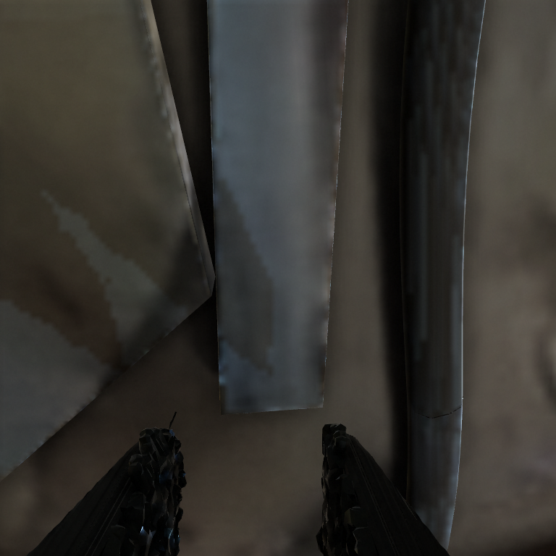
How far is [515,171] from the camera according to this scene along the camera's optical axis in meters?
0.099

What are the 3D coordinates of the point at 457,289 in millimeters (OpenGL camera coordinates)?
(27, -2, -96)

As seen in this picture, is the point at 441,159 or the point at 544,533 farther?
the point at 544,533

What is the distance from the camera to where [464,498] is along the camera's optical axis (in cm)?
13.1

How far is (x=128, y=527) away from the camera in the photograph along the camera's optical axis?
6.8 cm

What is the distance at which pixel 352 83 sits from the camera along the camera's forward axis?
9.3cm

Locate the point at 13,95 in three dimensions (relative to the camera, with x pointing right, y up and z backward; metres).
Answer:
(-0.035, 0.024, -0.085)

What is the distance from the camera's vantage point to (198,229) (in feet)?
0.315

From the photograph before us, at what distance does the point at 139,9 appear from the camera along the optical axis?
0.261 feet

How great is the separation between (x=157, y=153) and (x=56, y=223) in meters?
0.019

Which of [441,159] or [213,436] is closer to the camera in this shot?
[441,159]

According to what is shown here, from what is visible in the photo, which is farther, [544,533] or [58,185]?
[544,533]

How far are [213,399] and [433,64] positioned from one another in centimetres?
7.2

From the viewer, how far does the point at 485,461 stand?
0.126 metres

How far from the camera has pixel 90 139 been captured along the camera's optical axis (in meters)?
0.087

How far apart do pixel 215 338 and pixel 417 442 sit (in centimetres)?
4.0

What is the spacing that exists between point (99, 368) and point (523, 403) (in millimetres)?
77
